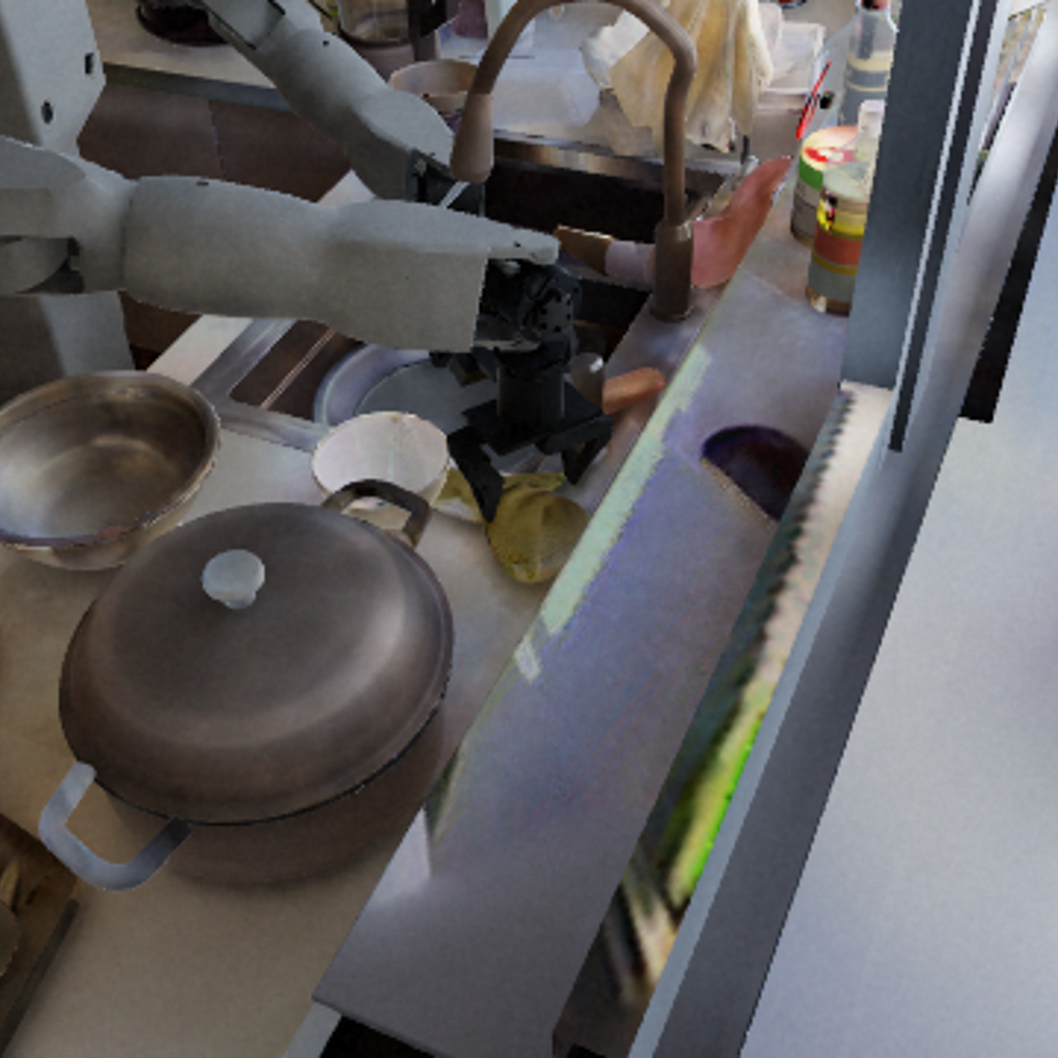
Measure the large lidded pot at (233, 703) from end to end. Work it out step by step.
Actual size: about 28.7 cm
Edge pixels: (123, 796), (387, 532)
Apparent size = sqrt((387 - 123)^2 + (796 - 532)^2) = 373 px
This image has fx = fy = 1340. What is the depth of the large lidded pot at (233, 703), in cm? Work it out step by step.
Depth = focal length * actual size / apparent size = 1340 * 28.7 / 373 = 103.1 cm
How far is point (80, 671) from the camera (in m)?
1.01
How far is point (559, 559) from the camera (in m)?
1.19
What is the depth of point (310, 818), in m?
0.96
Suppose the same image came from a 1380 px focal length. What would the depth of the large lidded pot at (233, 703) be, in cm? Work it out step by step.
Depth = focal length * actual size / apparent size = 1380 * 28.7 / 373 = 106.2 cm
